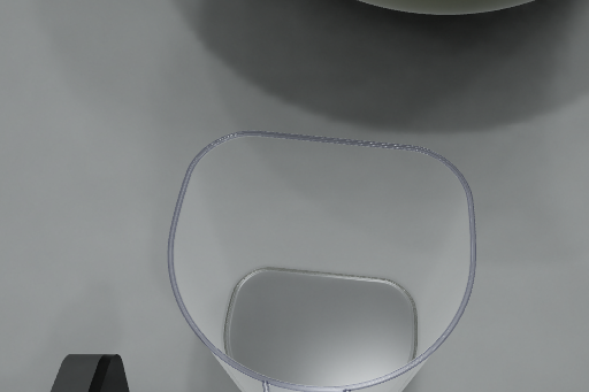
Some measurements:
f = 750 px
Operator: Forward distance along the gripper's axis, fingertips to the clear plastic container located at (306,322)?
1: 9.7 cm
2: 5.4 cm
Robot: 1
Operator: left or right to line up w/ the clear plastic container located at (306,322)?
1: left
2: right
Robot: 1
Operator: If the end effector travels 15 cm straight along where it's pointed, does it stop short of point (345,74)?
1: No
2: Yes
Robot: 2
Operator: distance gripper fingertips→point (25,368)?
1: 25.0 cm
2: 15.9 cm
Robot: 2
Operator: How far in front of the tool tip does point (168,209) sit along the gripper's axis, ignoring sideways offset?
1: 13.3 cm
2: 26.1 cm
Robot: 1
